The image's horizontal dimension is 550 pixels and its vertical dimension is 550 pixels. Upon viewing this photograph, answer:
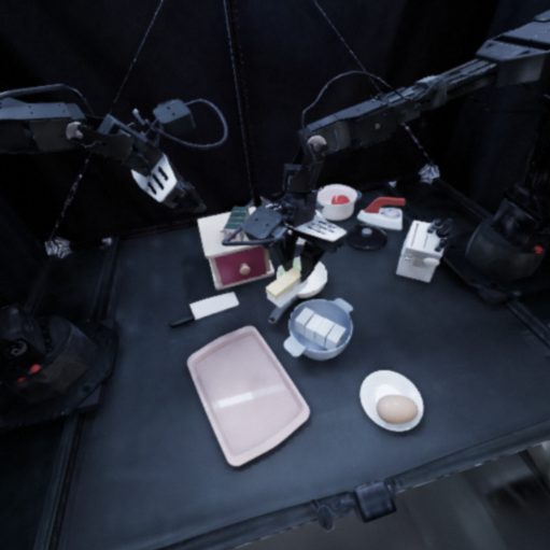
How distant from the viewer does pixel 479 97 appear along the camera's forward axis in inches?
30.16

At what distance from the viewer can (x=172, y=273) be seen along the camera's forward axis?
0.751 meters

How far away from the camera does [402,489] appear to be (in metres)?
0.408

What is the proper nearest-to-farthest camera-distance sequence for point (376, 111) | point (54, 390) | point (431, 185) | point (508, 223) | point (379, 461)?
point (376, 111), point (379, 461), point (54, 390), point (508, 223), point (431, 185)

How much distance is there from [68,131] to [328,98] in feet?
2.068

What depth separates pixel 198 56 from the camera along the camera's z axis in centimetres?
63.7

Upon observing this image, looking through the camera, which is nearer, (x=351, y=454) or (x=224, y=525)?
(x=224, y=525)

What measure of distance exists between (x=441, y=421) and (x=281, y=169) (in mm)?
718

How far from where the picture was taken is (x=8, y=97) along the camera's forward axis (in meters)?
0.339

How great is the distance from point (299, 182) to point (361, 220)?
0.489 metres

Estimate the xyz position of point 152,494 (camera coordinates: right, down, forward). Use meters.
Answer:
(-0.178, 0.318, 0.424)

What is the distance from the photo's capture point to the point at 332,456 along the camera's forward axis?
17.35 inches

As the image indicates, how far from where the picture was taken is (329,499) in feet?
1.330

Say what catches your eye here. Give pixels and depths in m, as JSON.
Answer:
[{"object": "black disc", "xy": [362, 242], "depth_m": 0.764}, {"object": "cleaver", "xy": [203, 309], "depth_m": 0.653}, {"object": "pink rectangular slab", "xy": [251, 403], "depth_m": 0.503}, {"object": "white red toy", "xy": [376, 212], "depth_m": 0.825}]

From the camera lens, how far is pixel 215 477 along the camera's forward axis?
43.3 cm

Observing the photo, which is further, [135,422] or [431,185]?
[431,185]

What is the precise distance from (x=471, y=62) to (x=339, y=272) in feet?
1.440

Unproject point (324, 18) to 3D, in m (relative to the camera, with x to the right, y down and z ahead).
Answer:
(0.109, -0.566, 0.646)
